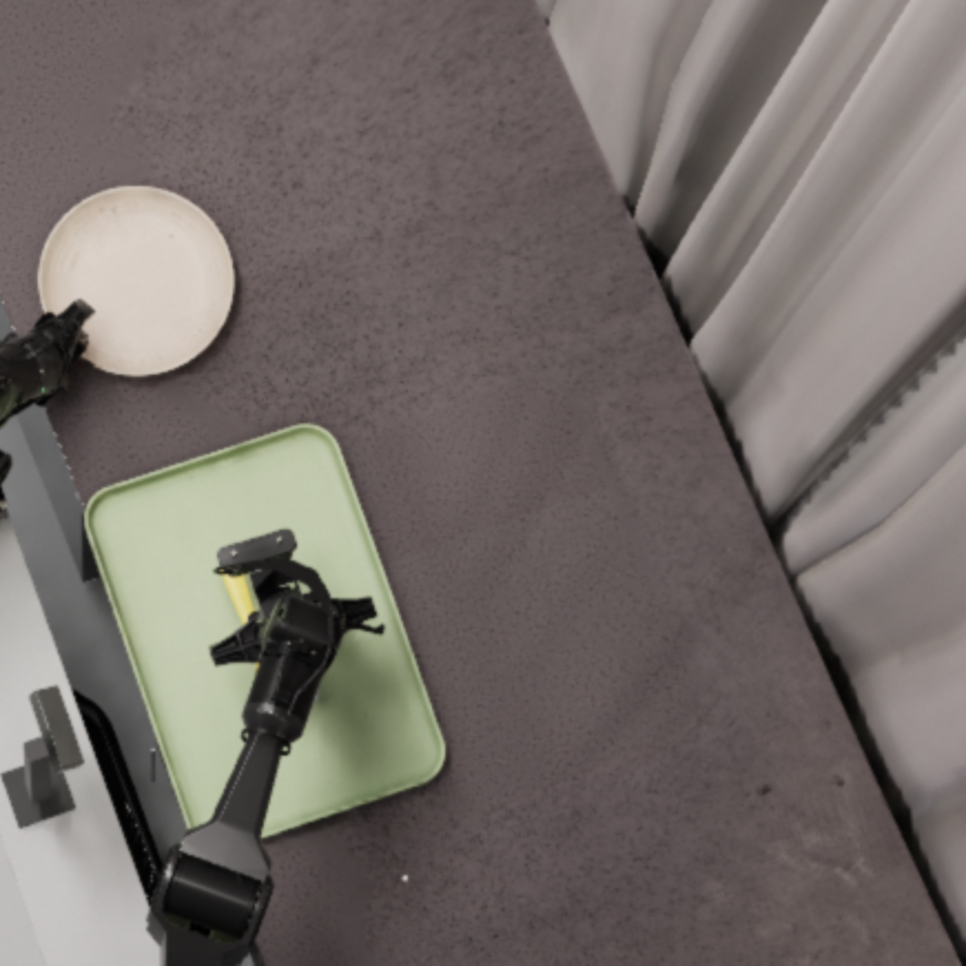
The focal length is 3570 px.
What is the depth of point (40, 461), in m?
4.154
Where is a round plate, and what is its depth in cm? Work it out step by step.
Location: (136, 233)
Endpoints: (80, 202), (196, 356)
Apparent size = √((196 - 80)² + (356 - 202)²) = 193 px
Real size ≈ 19.6 cm
Distance from the camera = focal length · real size / apparent size = 3570 · 19.6 / 193 = 362.5 cm
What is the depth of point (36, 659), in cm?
358.9
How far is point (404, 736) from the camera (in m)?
3.469
